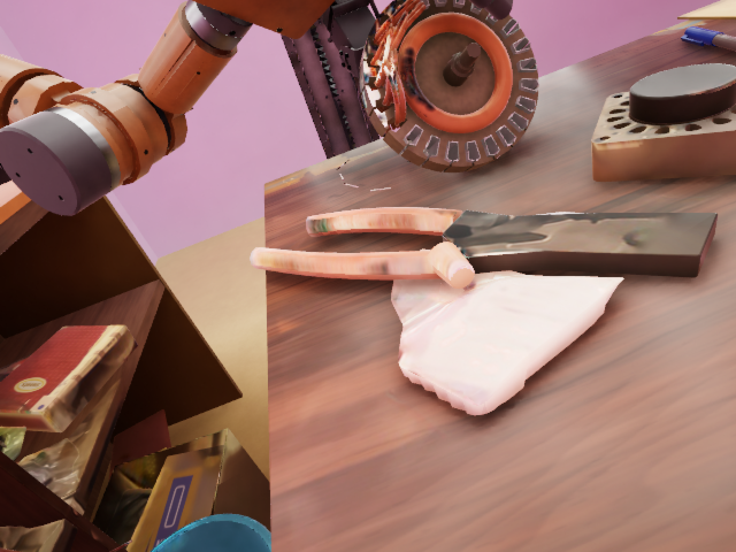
- Camera distance of the red box at (39, 382)?
[A] 648 centimeters
[B] 75 centimeters
[C] 316 centimeters
[D] 154 centimeters
- B
- Please compare the motor rotor at (460, 106) and the pliers at (631, 250) and say which is nearer to the camera.
[A] the motor rotor
[B] the pliers
- B
- Depth reading at the spot at (135, 412)?
[A] 70 centimeters
[B] 142 centimeters
[C] 34 centimeters
- B
- Depth estimate for the thick dark disc at (691, 97), please.
[A] 5 centimeters
[B] 10 centimeters
[C] 21 centimeters
- C
- Under 90 centimeters from the camera, the spot at (159, 407)?
[A] No
[B] Yes
- A
- Tell me the distance from the viewpoint to the spot at (10, 116).
[A] 18 centimeters
[B] 26 centimeters
[C] 38 centimeters
[D] 12 centimeters
- C
